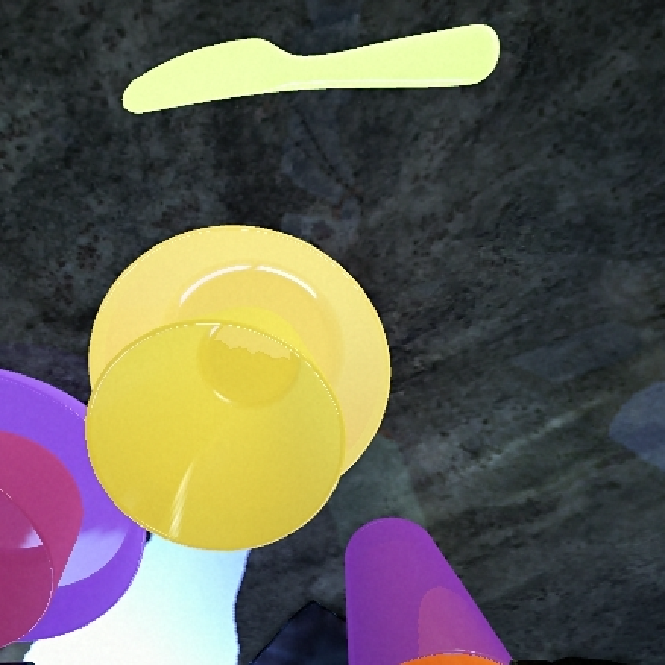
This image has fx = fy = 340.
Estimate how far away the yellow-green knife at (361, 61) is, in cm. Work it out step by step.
Real size ≈ 16.6 cm
Opposite edges: (133, 81), (499, 49)
Size in the image = √((499 - 133)² + (81 - 49)²) = 367 px
Depth = focal length · real size / size in the image = 340 · 16.6 / 367 = 15.4 cm
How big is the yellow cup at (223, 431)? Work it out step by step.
Real size ≈ 7.6 cm
Opposite edges: (95, 474), (335, 395)
Size in the image = √((335 - 95)² + (474 - 395)²) = 253 px
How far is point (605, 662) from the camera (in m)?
0.246
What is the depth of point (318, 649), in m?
0.241
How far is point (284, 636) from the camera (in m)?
0.239
